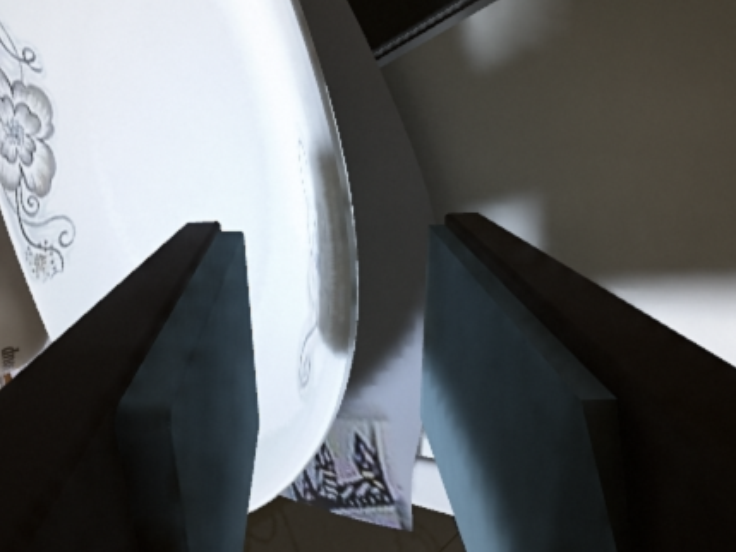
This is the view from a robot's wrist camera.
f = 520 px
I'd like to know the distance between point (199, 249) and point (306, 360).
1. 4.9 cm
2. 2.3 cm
1
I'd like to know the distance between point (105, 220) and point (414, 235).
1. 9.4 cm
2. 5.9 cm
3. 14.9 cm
3
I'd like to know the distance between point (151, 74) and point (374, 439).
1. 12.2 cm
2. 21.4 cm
1
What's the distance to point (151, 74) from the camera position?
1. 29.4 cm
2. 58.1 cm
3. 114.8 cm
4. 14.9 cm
4
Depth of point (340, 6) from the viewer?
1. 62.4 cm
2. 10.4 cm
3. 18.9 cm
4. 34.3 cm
2
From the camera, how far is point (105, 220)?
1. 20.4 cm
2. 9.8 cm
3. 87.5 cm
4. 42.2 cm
1
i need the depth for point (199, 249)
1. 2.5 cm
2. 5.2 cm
2
